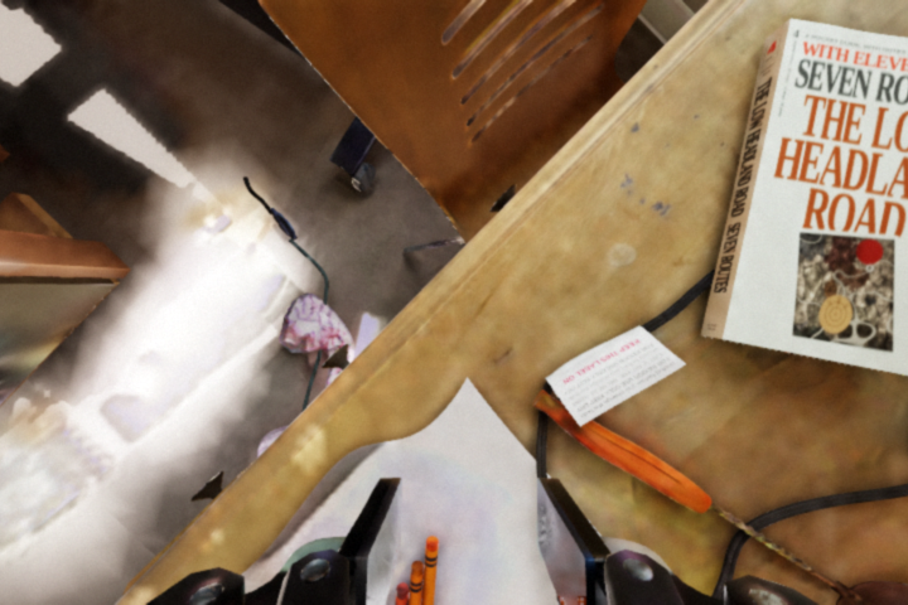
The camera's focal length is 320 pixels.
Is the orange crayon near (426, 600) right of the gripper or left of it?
Confirmed: left.
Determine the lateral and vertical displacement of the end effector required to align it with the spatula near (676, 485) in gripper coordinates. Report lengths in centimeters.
To line the gripper up with the spatula near (676, 485) in its own frame, it should move 12.5 centimeters to the right and 3.5 centimeters down.
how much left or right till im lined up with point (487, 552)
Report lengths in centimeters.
1.7 centimeters to the right, roughly.
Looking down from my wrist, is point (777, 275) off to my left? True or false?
false
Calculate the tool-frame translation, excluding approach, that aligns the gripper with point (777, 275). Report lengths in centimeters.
The in-plane displacement from the gripper axis to point (777, 275) amounts to 16.9 centimeters to the right and 8.6 centimeters up.
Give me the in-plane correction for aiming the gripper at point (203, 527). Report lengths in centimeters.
Slide 17.0 centimeters to the left and 7.6 centimeters down.
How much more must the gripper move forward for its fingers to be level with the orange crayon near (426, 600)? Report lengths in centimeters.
About 9.9 centimeters along the axis.
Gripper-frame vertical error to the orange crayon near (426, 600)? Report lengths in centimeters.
It's 11.0 centimeters down.
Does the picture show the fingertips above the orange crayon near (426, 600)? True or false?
True.
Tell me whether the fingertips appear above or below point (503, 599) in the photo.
The fingertips appear above point (503, 599) in the photo.
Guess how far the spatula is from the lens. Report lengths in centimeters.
18.8 centimeters.
